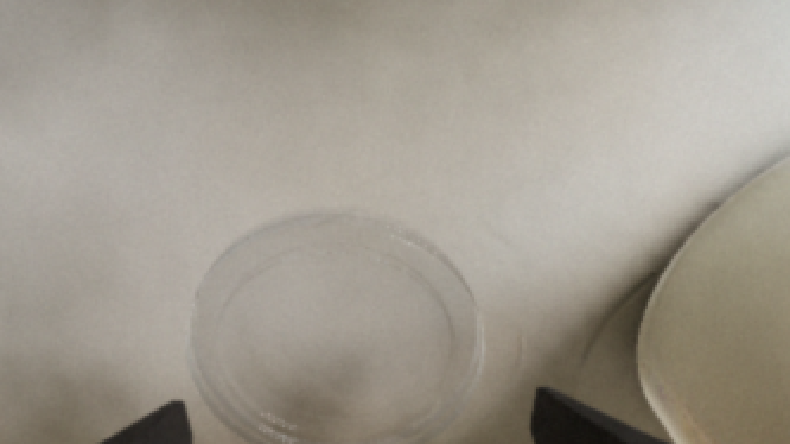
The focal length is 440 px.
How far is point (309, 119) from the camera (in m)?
0.154
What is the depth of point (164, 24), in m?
0.142
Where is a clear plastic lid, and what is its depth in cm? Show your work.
Position in the image: (319, 319)
Opposite edges: (185, 340), (483, 340)
Size in pixels = 483 - 185 = 298 px
Real size ≈ 12.0 cm
Depth = focal length · real size / size in pixels = 440 · 12.0 / 298 = 17.7 cm
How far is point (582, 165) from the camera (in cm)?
16.0
